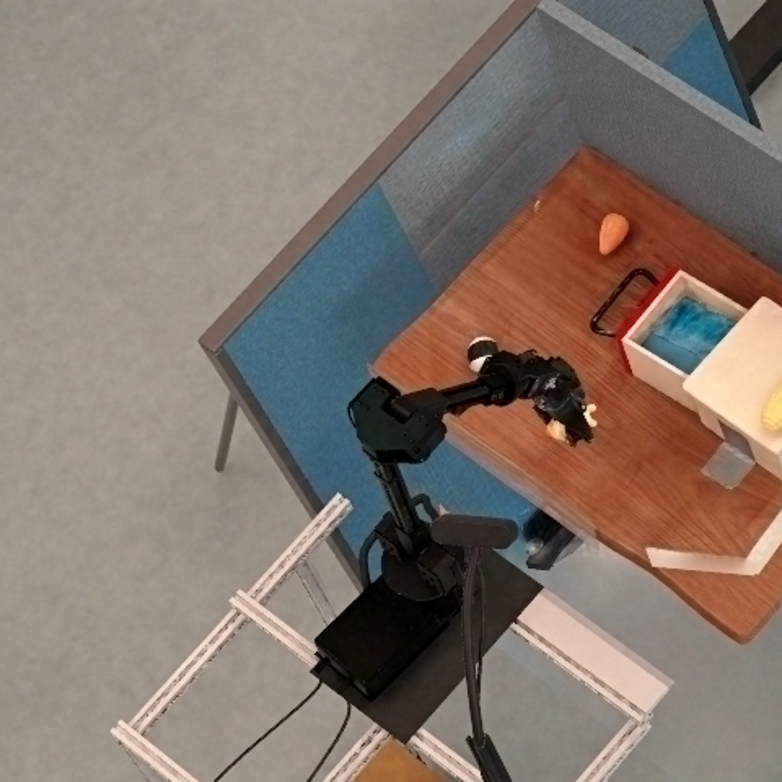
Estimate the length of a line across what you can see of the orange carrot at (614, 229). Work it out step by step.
Physical span ≈ 5.0 cm
Endpoints: (606, 253), (619, 215)
Span in pixels = √((619 - 606)² + (253 - 215)²) = 40 px
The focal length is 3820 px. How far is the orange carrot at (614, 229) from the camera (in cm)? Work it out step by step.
Depth = focal length · physical span / span in pixels = 3820 · 5.0 / 40 = 477.5 cm
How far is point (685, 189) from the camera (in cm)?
465.8
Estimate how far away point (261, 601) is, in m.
4.571
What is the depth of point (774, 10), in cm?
564.5
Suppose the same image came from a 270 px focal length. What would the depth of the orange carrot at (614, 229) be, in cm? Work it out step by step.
Depth = focal length · physical span / span in pixels = 270 · 5.0 / 40 = 33.8 cm
